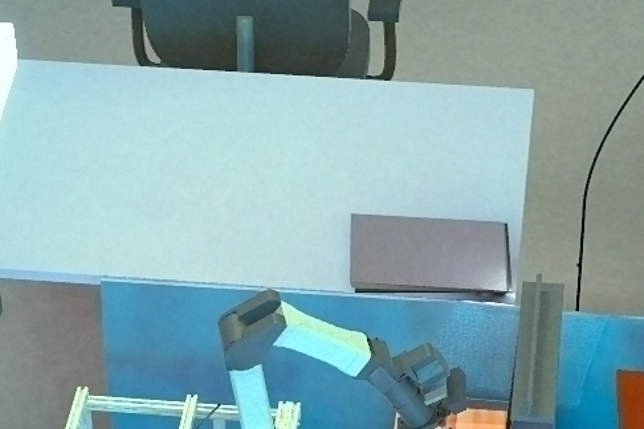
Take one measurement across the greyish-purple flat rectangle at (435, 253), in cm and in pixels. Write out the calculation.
True size ≈ 31.0 cm
Edges: (350, 252), (510, 254)
Size in pixels = √((510 - 350)² + (254 - 252)²) = 160 px
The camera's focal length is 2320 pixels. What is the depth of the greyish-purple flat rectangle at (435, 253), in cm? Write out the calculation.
Distance from the camera = focal length · true size / size in pixels = 2320 · 31.0 / 160 = 449.5 cm
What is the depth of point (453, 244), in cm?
451.5
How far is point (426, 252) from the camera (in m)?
4.50
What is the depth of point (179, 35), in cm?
513.1
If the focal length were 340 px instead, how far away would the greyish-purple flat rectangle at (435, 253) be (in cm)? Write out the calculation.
Distance from the camera = focal length · true size / size in pixels = 340 · 31.0 / 160 = 65.9 cm
